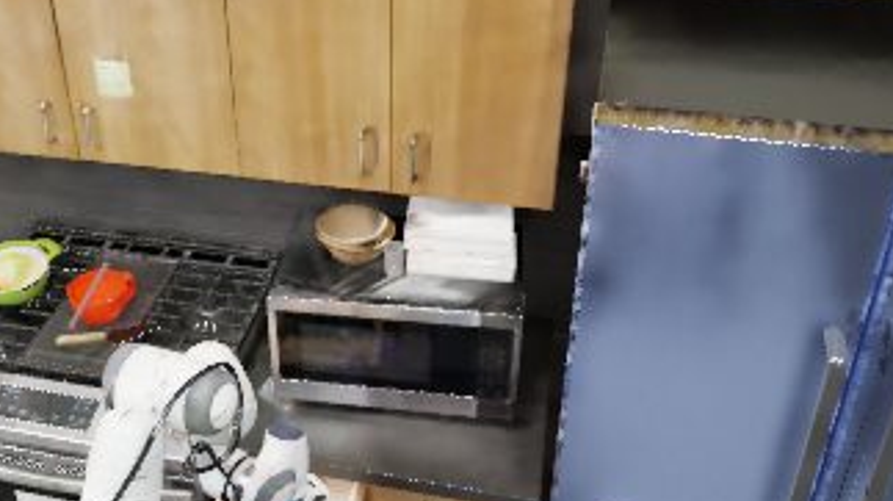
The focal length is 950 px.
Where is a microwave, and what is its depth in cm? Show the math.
Location: (407, 358)
Endpoints: (268, 305), (522, 323)
Span in the image = √((522 - 268)² + (323 - 305)²) = 255 px
Real span ≈ 53.6 cm
Depth = focal length · real span / span in the image = 950 · 53.6 / 255 = 199.7 cm
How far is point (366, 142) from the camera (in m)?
1.97
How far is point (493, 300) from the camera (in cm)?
198.6
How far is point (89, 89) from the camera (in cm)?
208.3
